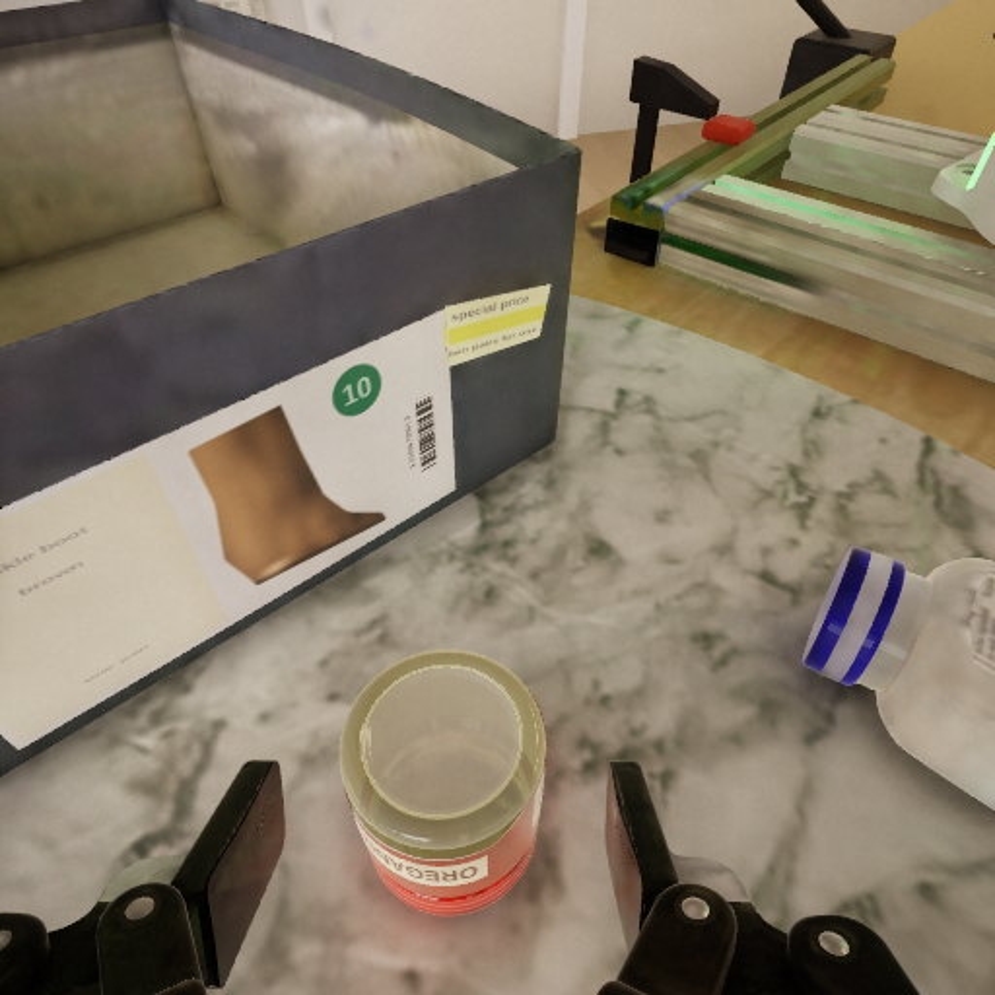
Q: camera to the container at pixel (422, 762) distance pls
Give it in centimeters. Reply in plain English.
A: Looks like 14.9 cm.
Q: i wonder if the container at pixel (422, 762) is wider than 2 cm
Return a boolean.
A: true
